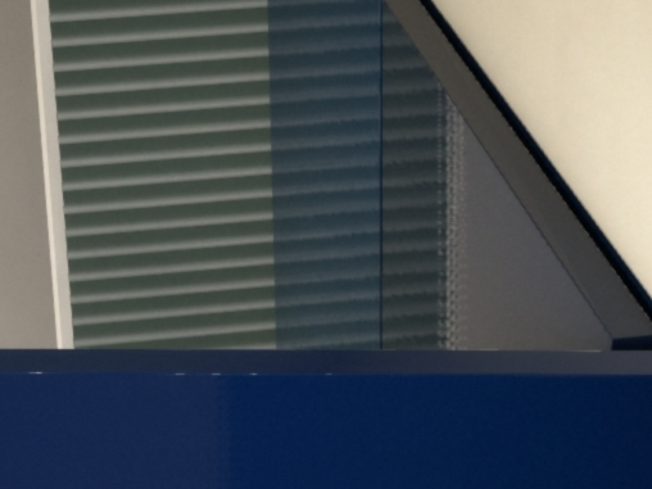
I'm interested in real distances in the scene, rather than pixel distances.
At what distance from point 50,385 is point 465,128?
1.001 feet

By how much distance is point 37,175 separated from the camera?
228.9cm

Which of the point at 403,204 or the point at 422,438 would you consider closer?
the point at 422,438

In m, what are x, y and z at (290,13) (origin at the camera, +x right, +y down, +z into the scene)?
(-0.026, -0.171, 1.505)

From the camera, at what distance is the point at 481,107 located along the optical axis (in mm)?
1006

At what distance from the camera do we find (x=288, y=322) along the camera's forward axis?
1663 millimetres

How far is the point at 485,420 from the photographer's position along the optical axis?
76.7 centimetres

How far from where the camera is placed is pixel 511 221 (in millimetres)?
920

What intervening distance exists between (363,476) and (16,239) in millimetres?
1585

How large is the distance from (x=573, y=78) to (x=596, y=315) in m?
0.133

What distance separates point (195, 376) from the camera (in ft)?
2.501

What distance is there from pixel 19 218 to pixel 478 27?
1332 mm

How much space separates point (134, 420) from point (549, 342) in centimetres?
19.9

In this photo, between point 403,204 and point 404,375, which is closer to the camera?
point 404,375

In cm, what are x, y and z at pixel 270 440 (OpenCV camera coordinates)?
(-2.1, 7.5, 77.3)

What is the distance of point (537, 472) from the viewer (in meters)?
0.776

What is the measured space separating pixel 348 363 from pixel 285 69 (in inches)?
31.83

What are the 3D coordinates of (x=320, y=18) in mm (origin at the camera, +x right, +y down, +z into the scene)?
(-4, -153, 1378)

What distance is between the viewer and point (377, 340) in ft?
4.171

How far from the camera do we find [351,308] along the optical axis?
4.458ft
